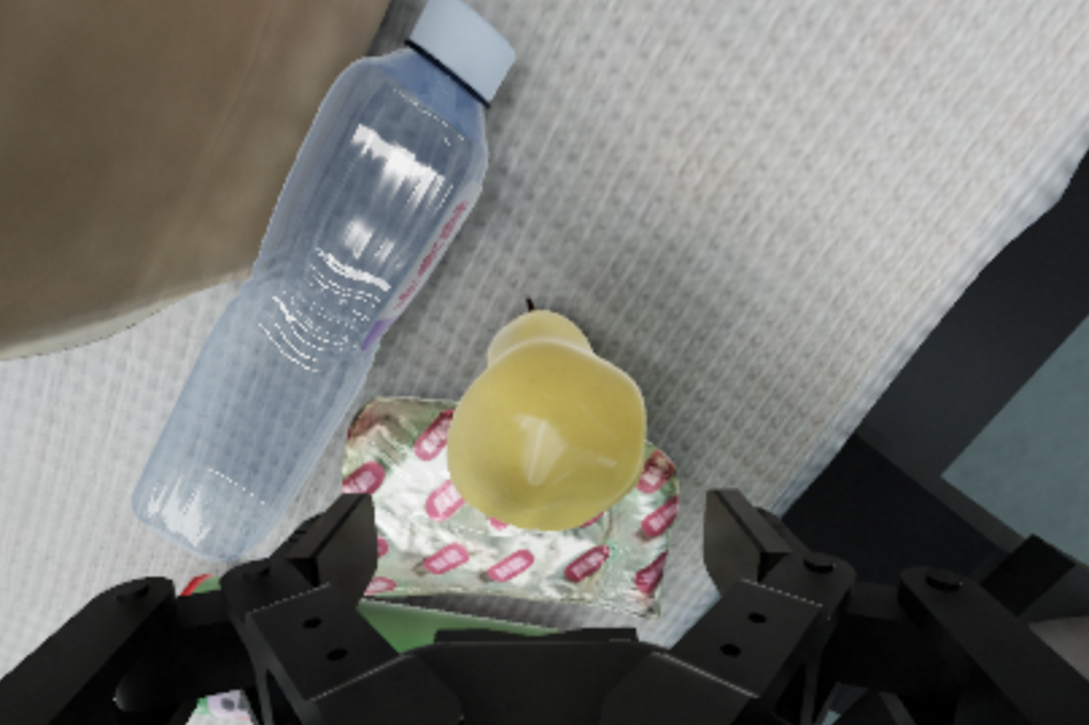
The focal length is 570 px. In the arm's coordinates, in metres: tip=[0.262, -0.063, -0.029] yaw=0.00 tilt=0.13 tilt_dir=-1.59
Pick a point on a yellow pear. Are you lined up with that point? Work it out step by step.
Yellow pear: at (559, 411)
Where the gripper would land: (540, 459)
Offset right in the image ~ 0.006 m
Offset up in the image ~ 0.016 m
Image right, in the arm's axes = (cos(yaw), sin(yaw)) = (cos(0.00), sin(0.00)) = (1.000, 0.000)
Image up, in the arm's axes = (-sin(yaw), cos(yaw)) = (0.000, 1.000)
Move = offset right * image right + offset up * image up = 0.006 * (1.000, 0.000) + 0.016 * (0.000, 1.000) = (0.006, 0.016) m
Goal = tip + move = (0.262, -0.063) + (0.006, 0.016) = (0.268, -0.047) m
Length of the move = sqrt(0.006**2 + 0.016**2) = 0.017 m
Lined up (within 0.02 m)? 0.017 < 0.02, so yes
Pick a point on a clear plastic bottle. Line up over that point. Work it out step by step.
Clear plastic bottle: at (319, 335)
Where the gripper would land: (540, 459)
Offset right in the image ~ -0.080 m
Offset up in the image ~ 0.033 m
Image right, in the arm's axes = (cos(yaw), sin(yaw)) = (cos(0.00), sin(0.00)) = (1.000, 0.000)
Image up, in the arm's axes = (-sin(yaw), cos(yaw)) = (0.000, 1.000)
Move = offset right * image right + offset up * image up = -0.080 * (1.000, 0.000) + 0.033 * (0.000, 1.000) = (-0.080, 0.033) m
Goal = tip + move = (0.262, -0.063) + (-0.080, 0.033) = (0.182, -0.030) m
Length of the move = sqrt((-0.080)**2 + 0.033**2) = 0.087 m
Lined up to begin with (within 0.02 m)? 0.087 >= 0.02, so no
